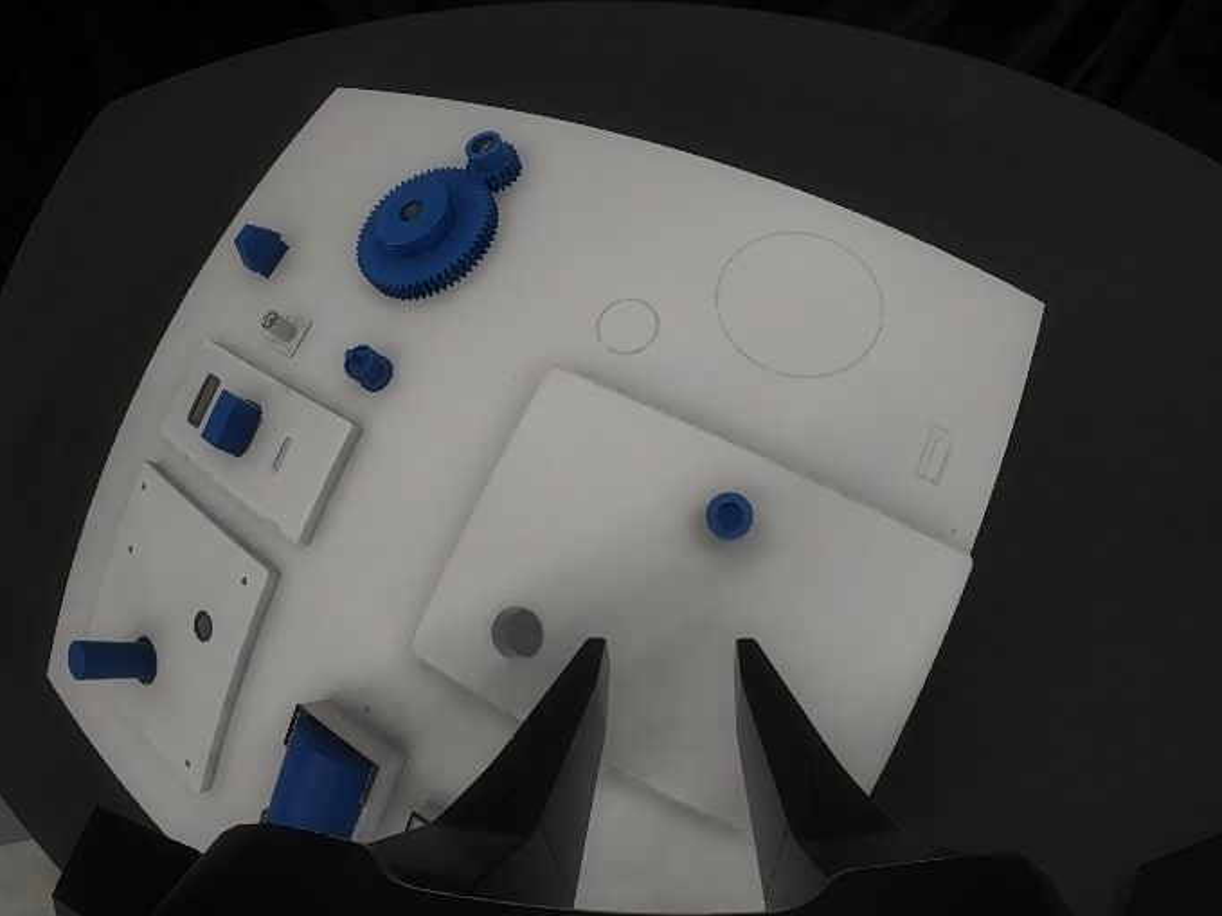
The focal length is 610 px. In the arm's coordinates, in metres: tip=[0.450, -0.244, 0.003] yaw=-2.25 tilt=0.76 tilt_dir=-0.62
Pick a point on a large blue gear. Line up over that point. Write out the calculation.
Large blue gear: pixel (445, 243)
Spot straight below the gripper: (683, 645)
Error right in the image ≈ -0.095 m
Error up in the image ≈ 0.147 m
Image right, in the arm's axes = (cos(yaw), sin(yaw)) = (cos(-2.25), sin(-2.25)) = (-0.628, -0.778)
Image up, in the arm's axes = (-sin(yaw), cos(yaw)) = (0.778, -0.628)
Move = error right * image right + error up * image up = -0.095 * (-0.628, -0.778) + 0.147 * (0.778, -0.628) = (0.174, -0.018) m
Goal = tip + move = (0.450, -0.244) + (0.174, -0.018) = (0.624, -0.262) m
Length of the move = sqrt(0.174^2 + (-0.018)^2) = 0.175 m
Lined up before the move (within 0.02 m)? 0.175 >= 0.02, so no
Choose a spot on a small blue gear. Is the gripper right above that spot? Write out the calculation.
Small blue gear: pixel (495, 159)
Spot straight below the gripper: (683, 645)
Error right in the image ≈ -0.077 m
Error up in the image ≈ 0.183 m
Image right, in the arm's axes = (cos(yaw), sin(yaw)) = (cos(-2.25), sin(-2.25)) = (-0.628, -0.778)
Image up, in the arm's axes = (-sin(yaw), cos(yaw)) = (0.778, -0.628)
Move = error right * image right + error up * image up = -0.077 * (-0.628, -0.778) + 0.183 * (0.778, -0.628) = (0.191, -0.055) m
Goal = tip + move = (0.450, -0.244) + (0.191, -0.055) = (0.641, -0.299) m
Length of the move = sqrt(0.191^2 + (-0.055)^2) = 0.199 m
Lined up (within 0.02 m)? 0.199 >= 0.02, so no
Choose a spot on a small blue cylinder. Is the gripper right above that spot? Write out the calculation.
Small blue cylinder: pixel (727, 511)
Spot straight below the gripper: (683, 645)
Error right in the image ≈ 0.013 m
Error up in the image ≈ 0.038 m
Image right, in the arm's axes = (cos(yaw), sin(yaw)) = (cos(-2.25), sin(-2.25)) = (-0.628, -0.778)
Image up, in the arm's axes = (-sin(yaw), cos(yaw)) = (0.778, -0.628)
Move = error right * image right + error up * image up = 0.013 * (-0.628, -0.778) + 0.038 * (0.778, -0.628) = (0.021, -0.034) m
Goal = tip + move = (0.450, -0.244) + (0.021, -0.034) = (0.471, -0.278) m
Length of the move = sqrt(0.021^2 + (-0.034)^2) = 0.040 m
Lined up (within 0.02 m)? 0.040 >= 0.02, so no
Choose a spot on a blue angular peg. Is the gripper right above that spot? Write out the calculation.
Blue angular peg: pixel (258, 256)
Spot straight below the gripper: (683, 645)
Error right in the image ≈ -0.197 m
Error up in the image ≈ 0.157 m
Image right, in the arm's axes = (cos(yaw), sin(yaw)) = (cos(-2.25), sin(-2.25)) = (-0.628, -0.778)
Image up, in the arm's axes = (-sin(yaw), cos(yaw)) = (0.778, -0.628)
Move = error right * image right + error up * image up = -0.197 * (-0.628, -0.778) + 0.157 * (0.778, -0.628) = (0.246, 0.055) m
Goal = tip + move = (0.450, -0.244) + (0.246, 0.055) = (0.696, -0.189) m
Length of the move = sqrt(0.246^2 + 0.055^2) = 0.252 m
Lined up (within 0.02 m)? 0.252 >= 0.02, so no
